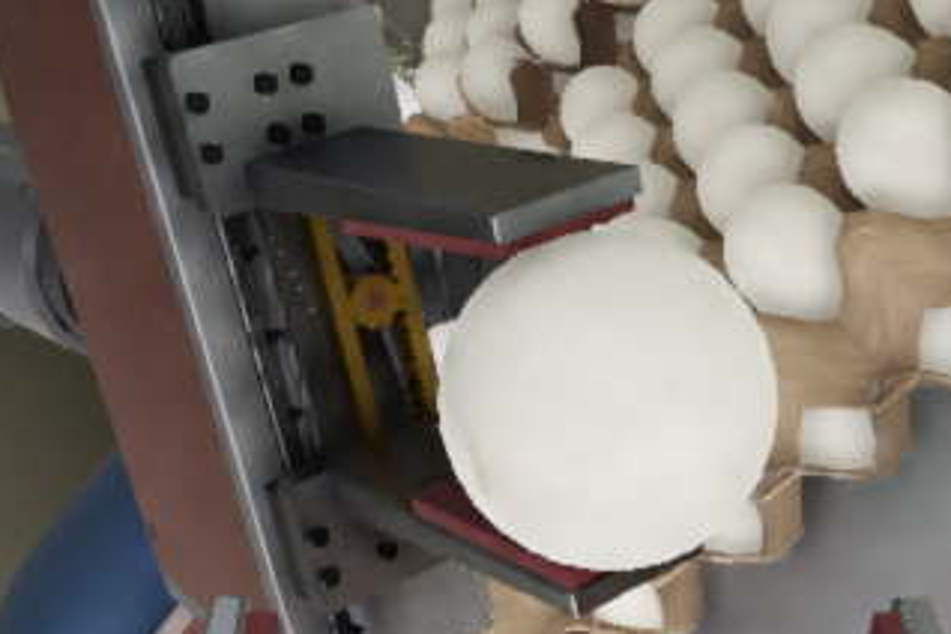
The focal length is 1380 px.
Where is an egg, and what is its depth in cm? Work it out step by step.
Location: (617, 351)
Endpoints: (437, 400), (777, 400)
Apparent size = 777 − 437 = 340 px
Real size ≈ 4.0 cm
Distance = focal length × real size / apparent size = 1380 × 4.0 / 340 = 16.2 cm
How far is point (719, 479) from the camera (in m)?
0.15
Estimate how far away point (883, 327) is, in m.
0.44
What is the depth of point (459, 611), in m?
0.28
